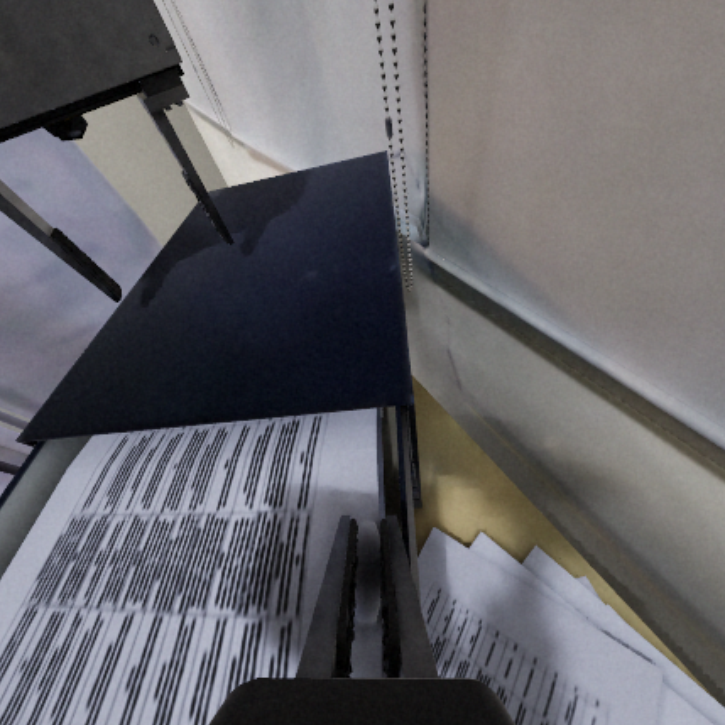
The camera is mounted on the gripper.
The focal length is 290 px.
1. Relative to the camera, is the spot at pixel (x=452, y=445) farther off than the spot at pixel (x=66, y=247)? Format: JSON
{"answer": true}
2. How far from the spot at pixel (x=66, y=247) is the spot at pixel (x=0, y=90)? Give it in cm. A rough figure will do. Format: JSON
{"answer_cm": 8}
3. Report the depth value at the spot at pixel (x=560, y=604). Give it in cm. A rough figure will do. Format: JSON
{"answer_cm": 26}
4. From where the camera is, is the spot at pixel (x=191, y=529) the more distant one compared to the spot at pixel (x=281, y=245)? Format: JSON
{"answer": false}
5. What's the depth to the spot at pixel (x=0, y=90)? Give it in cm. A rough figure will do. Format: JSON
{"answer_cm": 16}
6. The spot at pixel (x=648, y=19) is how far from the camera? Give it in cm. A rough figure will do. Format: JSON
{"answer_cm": 14}
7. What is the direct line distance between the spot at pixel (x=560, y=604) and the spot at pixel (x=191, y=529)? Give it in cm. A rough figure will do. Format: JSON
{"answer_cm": 34}
